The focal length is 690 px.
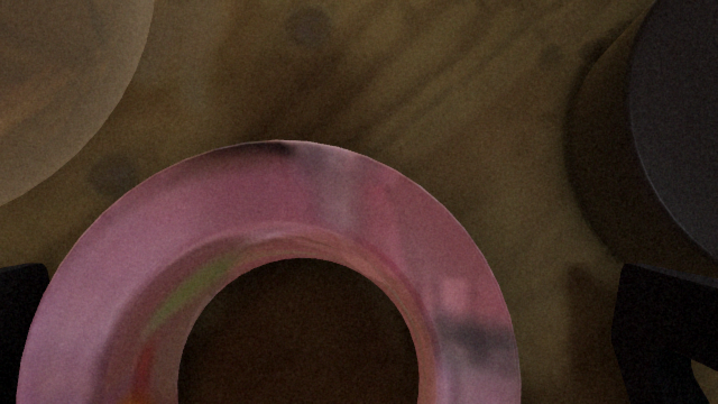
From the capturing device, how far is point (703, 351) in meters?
0.08

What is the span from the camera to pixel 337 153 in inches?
3.92

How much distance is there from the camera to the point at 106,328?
0.10 metres

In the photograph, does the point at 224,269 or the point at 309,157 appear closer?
the point at 309,157

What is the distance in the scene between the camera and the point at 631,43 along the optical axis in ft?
0.37

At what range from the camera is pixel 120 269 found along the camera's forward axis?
96 millimetres

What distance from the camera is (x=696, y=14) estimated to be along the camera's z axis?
11.2cm

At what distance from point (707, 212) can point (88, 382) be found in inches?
3.70

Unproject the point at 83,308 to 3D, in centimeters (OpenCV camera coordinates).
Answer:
(-3.8, 1.5, 9.5)

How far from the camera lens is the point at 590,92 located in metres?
0.13

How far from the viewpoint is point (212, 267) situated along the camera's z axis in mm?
115

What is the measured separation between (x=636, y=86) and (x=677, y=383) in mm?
46

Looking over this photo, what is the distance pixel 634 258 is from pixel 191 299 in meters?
0.08

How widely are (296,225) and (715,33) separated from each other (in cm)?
7.4

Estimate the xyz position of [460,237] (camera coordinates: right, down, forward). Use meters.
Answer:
(0.014, 0.005, 0.098)

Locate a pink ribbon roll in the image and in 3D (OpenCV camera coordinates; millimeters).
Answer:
(127, 351), at (-34, 22, 101)

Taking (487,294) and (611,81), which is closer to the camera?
(487,294)
